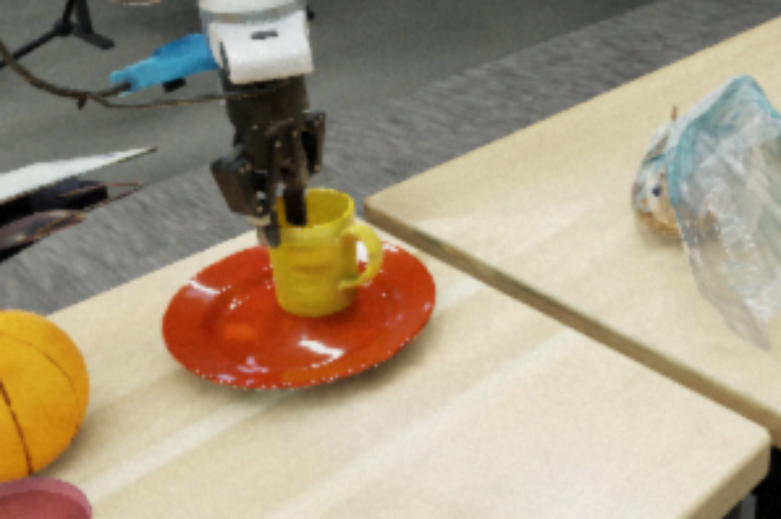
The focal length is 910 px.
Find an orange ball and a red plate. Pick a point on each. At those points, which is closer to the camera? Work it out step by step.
Orange ball: pixel (19, 420), depth: about 67.2 cm
Red plate: pixel (237, 342), depth: about 84.7 cm
Depths: 67.2 < 84.7
Closer to the camera: orange ball
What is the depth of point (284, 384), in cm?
74.6
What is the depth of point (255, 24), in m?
0.72
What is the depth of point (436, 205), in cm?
108.6
